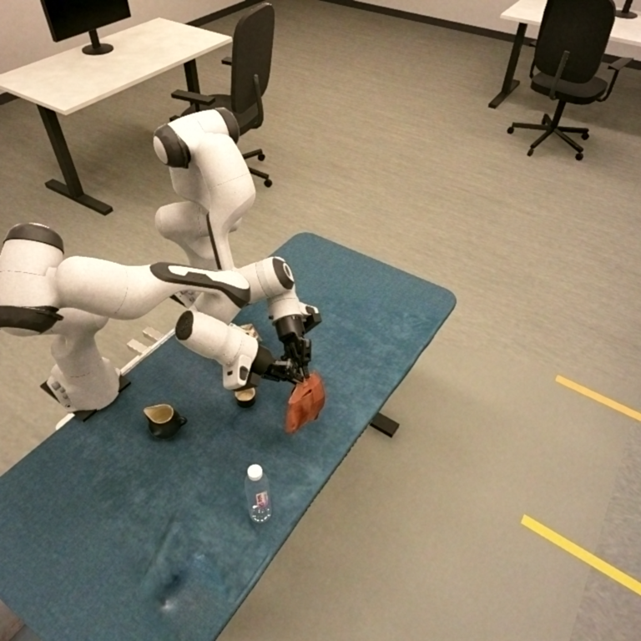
I'm wondering how far the clear plastic bottle at pixel (261, 492) is from the folded reddish-brown cloth at pixel (303, 410).
(A) 1.3 feet
(B) 3.5 feet
(C) 2.1 feet
(D) 0.8 feet
(D)
I'm wondering how far the spot at (419, 406) is from the black pitcher at pixel (167, 418).
(A) 4.3 feet
(B) 9.1 feet
(A)
I'm wondering how far the spot at (390, 281) is from the spot at (619, 553).
(A) 0.4 feet
(B) 1.0 feet
(C) 2.1 feet
(D) 4.4 feet
(D)
